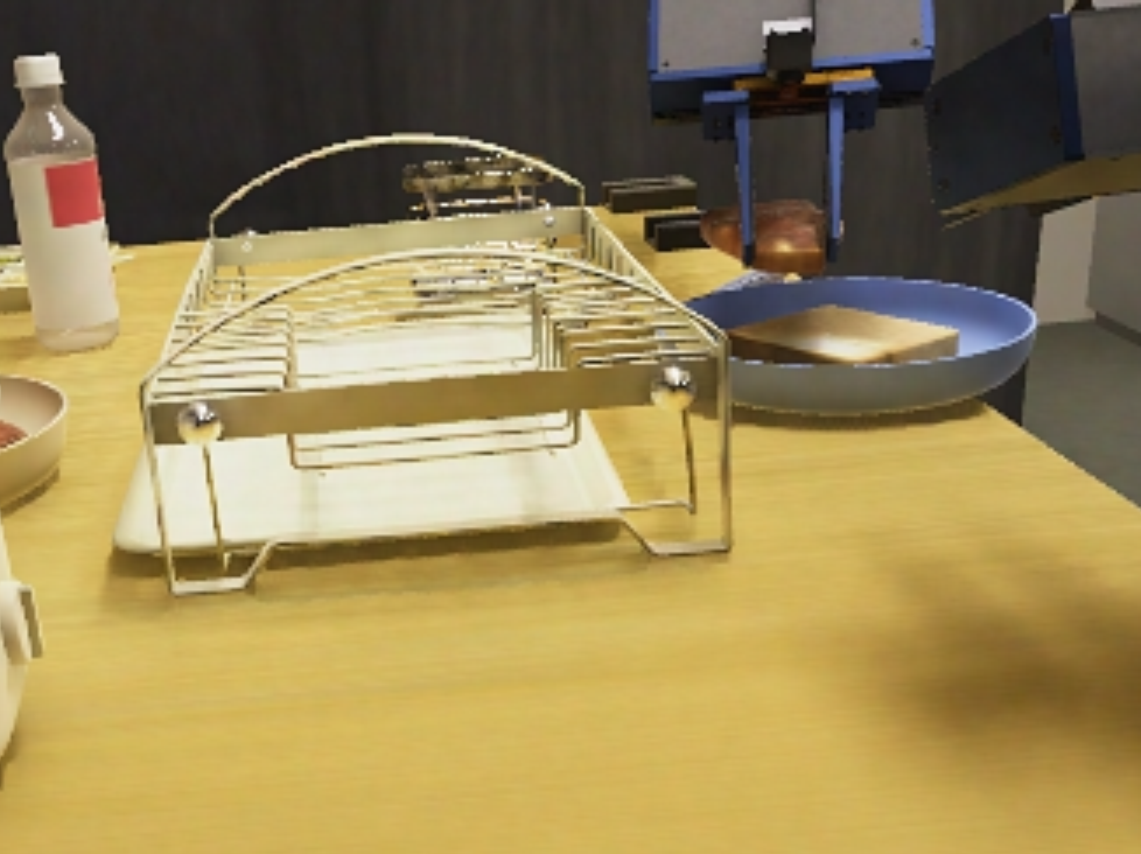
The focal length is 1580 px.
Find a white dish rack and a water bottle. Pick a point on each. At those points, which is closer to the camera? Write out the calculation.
White dish rack: pixel (558, 383), depth ~ 67.2 cm
Water bottle: pixel (89, 313), depth ~ 111.8 cm
Comparison: 67.2 < 111.8
Answer: white dish rack
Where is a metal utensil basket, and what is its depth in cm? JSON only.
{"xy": [407, 183], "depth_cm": 107.6}
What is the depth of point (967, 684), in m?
0.564
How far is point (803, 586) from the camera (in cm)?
65.3
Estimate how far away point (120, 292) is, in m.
1.306
